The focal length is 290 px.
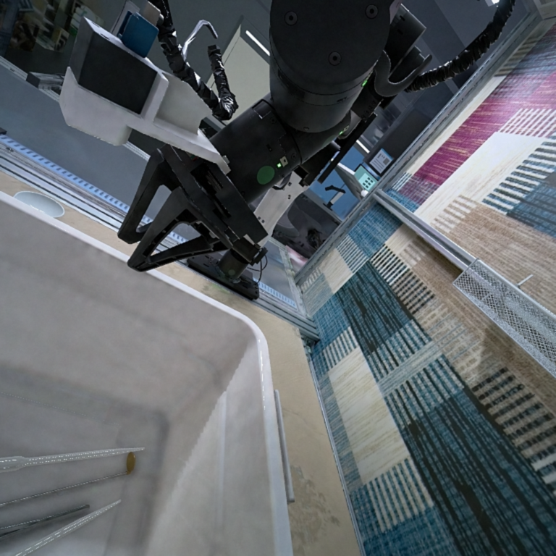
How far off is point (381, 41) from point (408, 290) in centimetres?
59.0

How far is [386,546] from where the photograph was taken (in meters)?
0.446

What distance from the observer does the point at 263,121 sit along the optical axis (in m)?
0.206

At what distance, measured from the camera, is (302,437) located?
0.492 meters

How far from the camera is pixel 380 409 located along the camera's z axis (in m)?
0.566

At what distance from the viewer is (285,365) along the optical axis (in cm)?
62.0

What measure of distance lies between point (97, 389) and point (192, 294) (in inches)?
6.38

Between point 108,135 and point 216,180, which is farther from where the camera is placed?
point 216,180

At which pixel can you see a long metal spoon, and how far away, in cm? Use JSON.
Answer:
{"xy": [130, 455], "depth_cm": 30.0}

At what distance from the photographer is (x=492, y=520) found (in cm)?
36.6

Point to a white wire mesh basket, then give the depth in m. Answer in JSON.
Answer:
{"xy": [531, 348], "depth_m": 0.378}

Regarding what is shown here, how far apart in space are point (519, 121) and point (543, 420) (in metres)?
0.610

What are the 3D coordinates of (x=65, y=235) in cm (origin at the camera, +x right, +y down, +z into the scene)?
(-17.7, -3.5, 24.3)

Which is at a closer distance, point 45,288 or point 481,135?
point 45,288

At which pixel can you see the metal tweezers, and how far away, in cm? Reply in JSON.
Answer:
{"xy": [27, 528], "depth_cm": 21.9}

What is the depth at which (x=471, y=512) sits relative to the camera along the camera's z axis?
0.386 metres

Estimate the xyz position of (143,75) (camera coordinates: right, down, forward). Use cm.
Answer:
(-6.8, -10.3, 14.8)

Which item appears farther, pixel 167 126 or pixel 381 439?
pixel 381 439

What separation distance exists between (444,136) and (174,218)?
89.3cm

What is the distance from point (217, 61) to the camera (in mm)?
239
